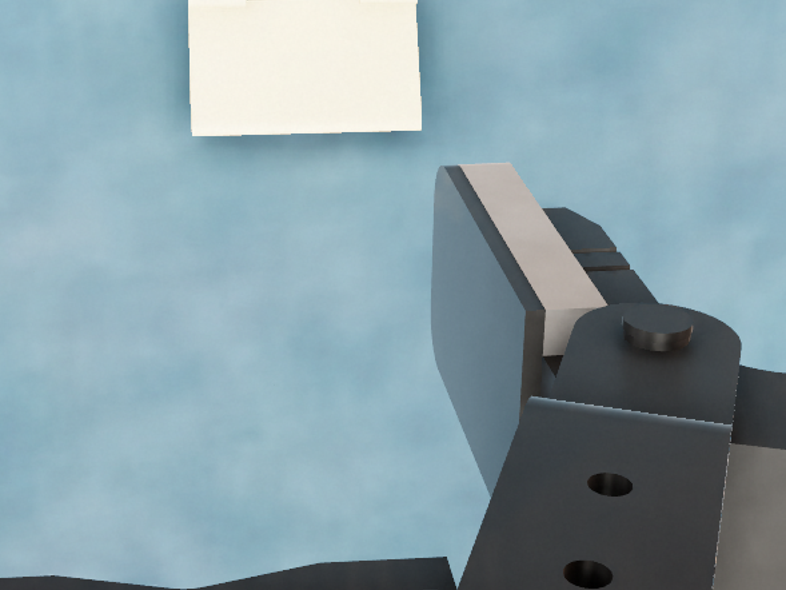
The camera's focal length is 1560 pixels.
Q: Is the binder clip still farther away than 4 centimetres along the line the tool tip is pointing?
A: Yep
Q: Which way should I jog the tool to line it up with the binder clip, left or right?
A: Right
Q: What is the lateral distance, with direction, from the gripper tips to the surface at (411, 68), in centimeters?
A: 3.5 centimetres to the right
